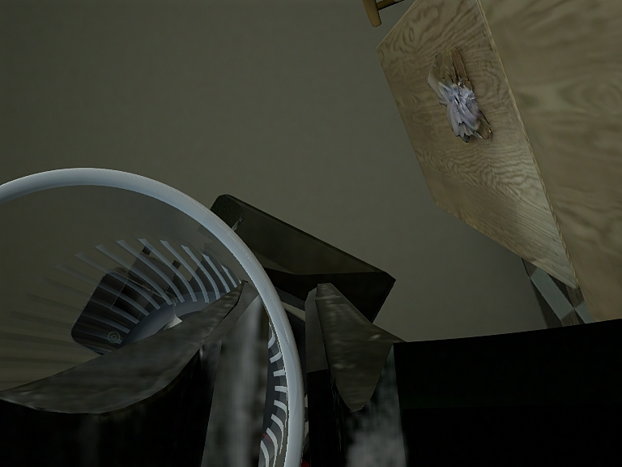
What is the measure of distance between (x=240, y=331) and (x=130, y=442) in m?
0.04

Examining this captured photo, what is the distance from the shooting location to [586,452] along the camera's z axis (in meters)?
0.04

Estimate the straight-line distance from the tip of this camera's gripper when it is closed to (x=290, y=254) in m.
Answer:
0.09

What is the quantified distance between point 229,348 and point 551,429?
0.04m

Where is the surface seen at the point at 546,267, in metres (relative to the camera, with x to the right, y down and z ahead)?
(0.446, 0.064, 1.135)

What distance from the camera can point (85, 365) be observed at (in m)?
0.06

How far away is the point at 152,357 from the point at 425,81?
5.004ft

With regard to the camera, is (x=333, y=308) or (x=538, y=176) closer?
(x=333, y=308)

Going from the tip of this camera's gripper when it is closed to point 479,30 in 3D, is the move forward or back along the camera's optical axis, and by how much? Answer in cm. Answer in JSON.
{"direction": "forward", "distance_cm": 85.1}

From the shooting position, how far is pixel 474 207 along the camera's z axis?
1543mm

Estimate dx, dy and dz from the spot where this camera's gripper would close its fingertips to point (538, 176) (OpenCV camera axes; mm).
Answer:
(375, -102, 860)

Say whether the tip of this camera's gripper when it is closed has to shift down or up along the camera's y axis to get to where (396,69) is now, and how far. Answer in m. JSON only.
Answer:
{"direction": "up", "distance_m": 0.511}

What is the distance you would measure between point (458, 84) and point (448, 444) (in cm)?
113.6

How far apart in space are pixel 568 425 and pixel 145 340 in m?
0.05

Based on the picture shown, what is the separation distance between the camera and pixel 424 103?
5.328ft

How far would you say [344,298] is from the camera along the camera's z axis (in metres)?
0.10

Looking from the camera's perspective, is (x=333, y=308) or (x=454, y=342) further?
(x=333, y=308)

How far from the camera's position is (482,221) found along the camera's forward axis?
4.983 feet

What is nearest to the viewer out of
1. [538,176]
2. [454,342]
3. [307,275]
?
[454,342]

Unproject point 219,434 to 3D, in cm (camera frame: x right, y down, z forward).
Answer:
(-1.0, 2.2, 6.6)

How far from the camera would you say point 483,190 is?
1377 millimetres

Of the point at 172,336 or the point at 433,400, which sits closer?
the point at 433,400

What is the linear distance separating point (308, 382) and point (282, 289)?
123 mm

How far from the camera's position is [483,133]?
3.671 feet

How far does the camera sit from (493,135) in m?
1.13

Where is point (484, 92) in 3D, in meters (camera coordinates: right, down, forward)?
(0.311, -0.252, 1.074)

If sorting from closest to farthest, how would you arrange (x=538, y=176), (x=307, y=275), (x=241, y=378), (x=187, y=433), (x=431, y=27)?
(x=187, y=433) < (x=241, y=378) < (x=307, y=275) < (x=538, y=176) < (x=431, y=27)
